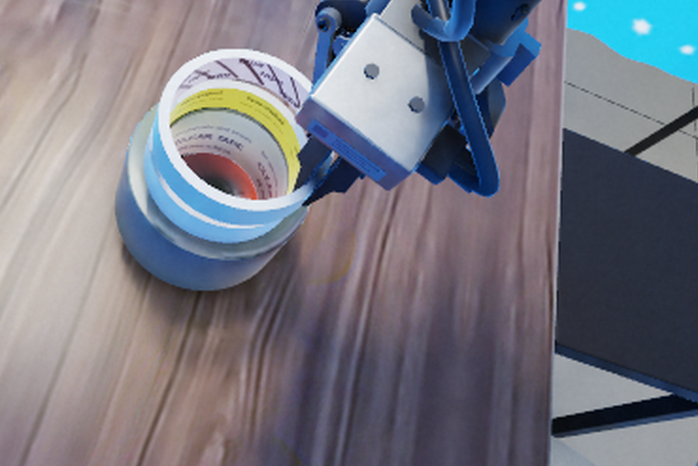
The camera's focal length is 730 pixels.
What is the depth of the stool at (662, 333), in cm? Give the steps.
True span ≈ 36.8 cm
Edges: (659, 422), (668, 170)
Span in the image = √((668 - 659)² + (422 - 170)²) = 252 px
Depth = focal length · true span / span in the image = 730 · 36.8 / 252 = 106.6 cm
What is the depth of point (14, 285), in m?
0.432
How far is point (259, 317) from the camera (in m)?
0.474
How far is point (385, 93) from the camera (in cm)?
26.0
